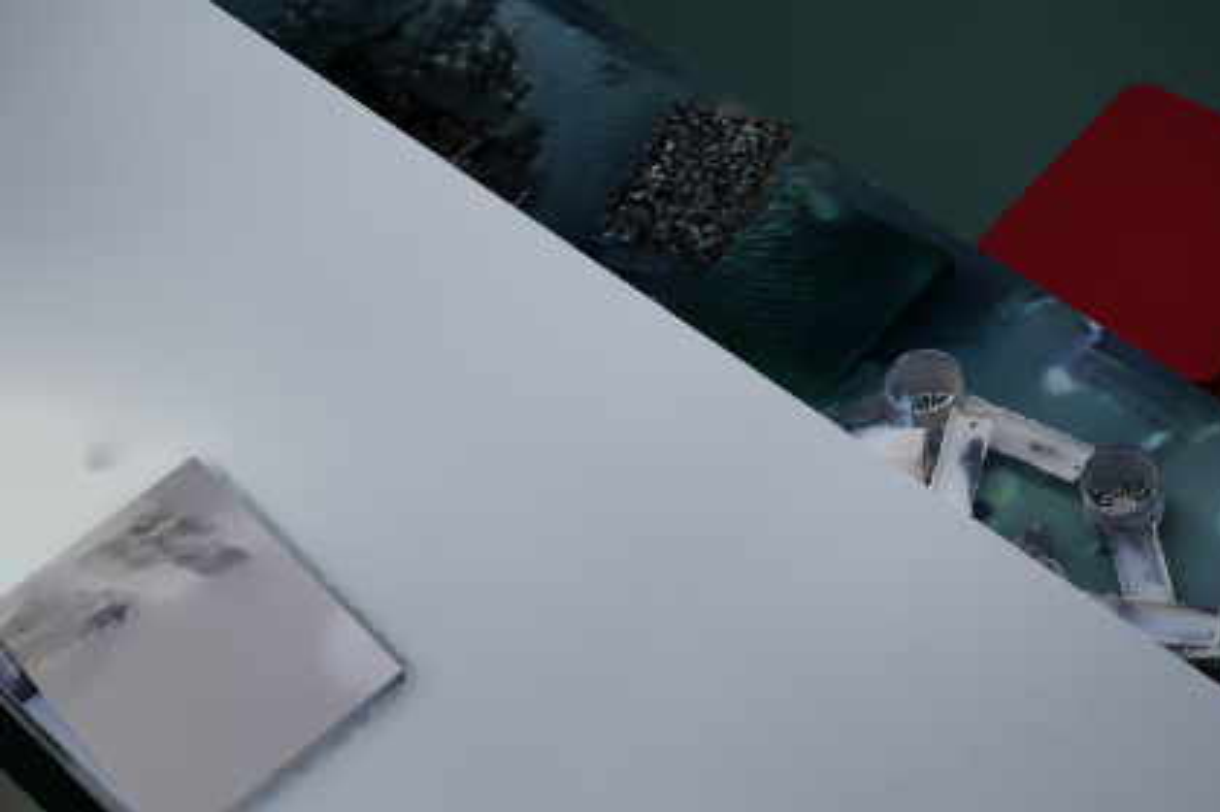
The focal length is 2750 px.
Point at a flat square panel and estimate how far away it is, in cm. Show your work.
Position in the image: (132, 662)
Endpoints: (81, 739), (296, 560)
Apparent size = sqrt((296 - 81)^2 + (739 - 560)^2) = 280 px
Physical size ≈ 14.8 cm
Depth = focal length * physical size / apparent size = 2750 * 14.8 / 280 = 145.4 cm
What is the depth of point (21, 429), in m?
1.603
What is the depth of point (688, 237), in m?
2.215
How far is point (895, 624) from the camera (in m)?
1.409
